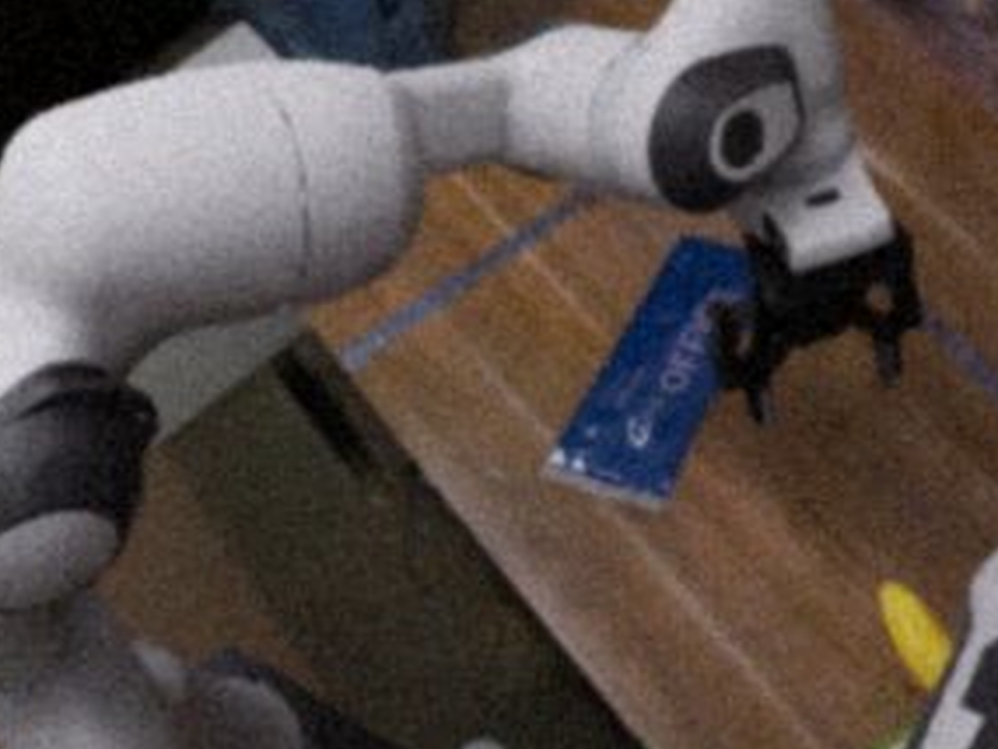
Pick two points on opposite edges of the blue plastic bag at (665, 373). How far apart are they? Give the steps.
True span ≈ 11.0 cm
Endpoints: (613, 347), (714, 398)
Apparent span = √((714 - 613)² + (398 - 347)²) = 113 px
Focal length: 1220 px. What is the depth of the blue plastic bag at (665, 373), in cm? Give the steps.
Distance from the camera = focal length × true span / apparent span = 1220 × 11.0 / 113 = 118.8 cm
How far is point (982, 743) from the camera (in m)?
0.405
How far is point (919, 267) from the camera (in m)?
1.165
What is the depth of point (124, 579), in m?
2.070
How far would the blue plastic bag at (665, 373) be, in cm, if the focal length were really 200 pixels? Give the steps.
Distance from the camera = focal length × true span / apparent span = 200 × 11.0 / 113 = 19.5 cm
